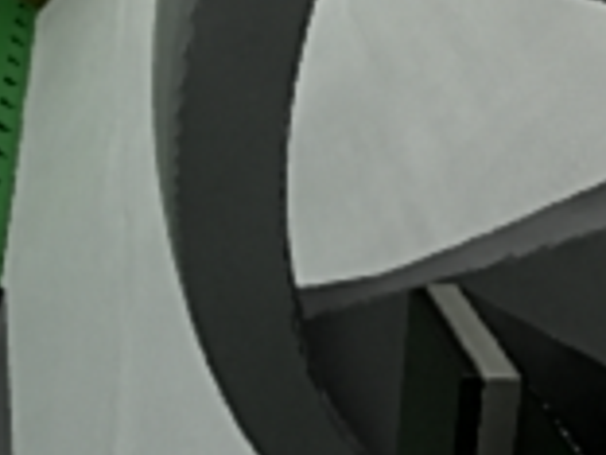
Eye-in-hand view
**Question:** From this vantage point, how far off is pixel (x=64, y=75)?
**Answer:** The estimated depth of pixel (x=64, y=75) from the camera is 1.054 m.

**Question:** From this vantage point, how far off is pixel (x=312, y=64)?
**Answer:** The estimated depth of pixel (x=312, y=64) from the camera is 0.643 m.

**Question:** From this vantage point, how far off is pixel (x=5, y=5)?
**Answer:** The estimated depth of pixel (x=5, y=5) from the camera is 1.223 m.

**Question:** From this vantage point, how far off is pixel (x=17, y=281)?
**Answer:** The estimated depth of pixel (x=17, y=281) from the camera is 0.874 m.

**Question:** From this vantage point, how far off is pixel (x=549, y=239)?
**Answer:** The estimated depth of pixel (x=549, y=239) from the camera is 0.159 m.

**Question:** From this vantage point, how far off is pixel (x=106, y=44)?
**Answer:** The estimated depth of pixel (x=106, y=44) from the camera is 0.988 m.

